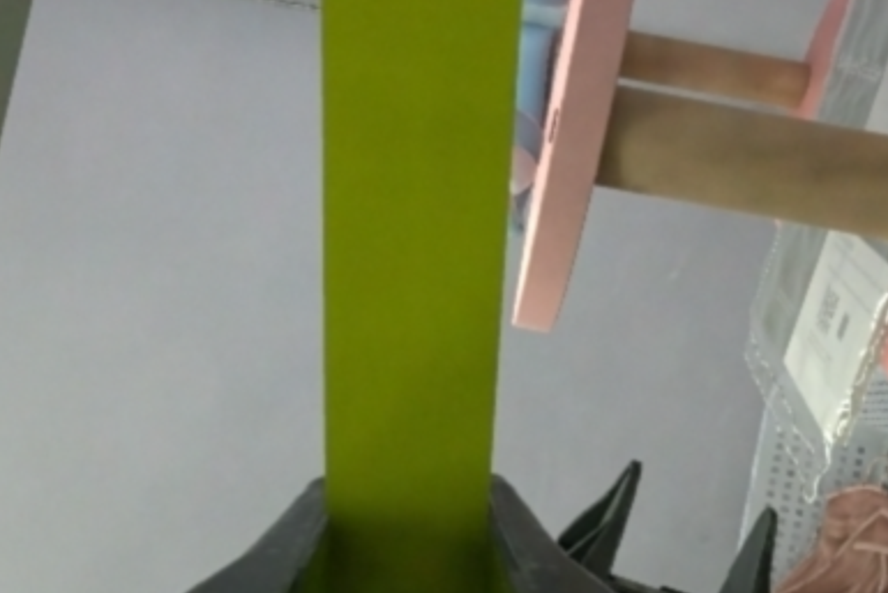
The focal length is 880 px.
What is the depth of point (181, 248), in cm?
92.8
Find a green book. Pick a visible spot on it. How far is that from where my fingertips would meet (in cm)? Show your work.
Where the fingertips would meet: at (413, 453), depth ≈ 13.8 cm
Green book: at (414, 554), depth ≈ 12.2 cm
Forward = object depth - fingertip depth = 12.2 - 13.8 = -1.6 cm
Right of the fingertips ≈ 0.1 cm
Down from the fingertips ≈ 1.3 cm
Distance = √(forward² + right² + down²) = √((-1.6)² + 0.1² + 1.3²) = 2.1 cm
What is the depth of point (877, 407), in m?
0.708
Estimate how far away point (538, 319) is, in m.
0.323
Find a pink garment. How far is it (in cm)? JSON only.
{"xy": [863, 557], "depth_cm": 73.7}
